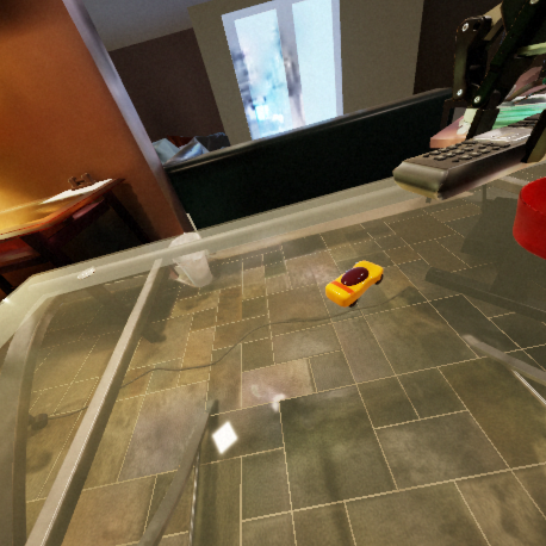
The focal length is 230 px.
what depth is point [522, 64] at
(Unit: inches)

Approximately 6.8 inches.

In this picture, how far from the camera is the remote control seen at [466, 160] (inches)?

Approximately 6.5 inches.

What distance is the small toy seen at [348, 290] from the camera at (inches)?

Approximately 8.8 inches.

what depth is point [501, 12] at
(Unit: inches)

Approximately 6.6 inches.

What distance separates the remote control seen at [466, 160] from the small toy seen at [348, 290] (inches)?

Approximately 5.4 inches.

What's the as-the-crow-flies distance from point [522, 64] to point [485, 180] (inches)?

Approximately 3.8 inches.

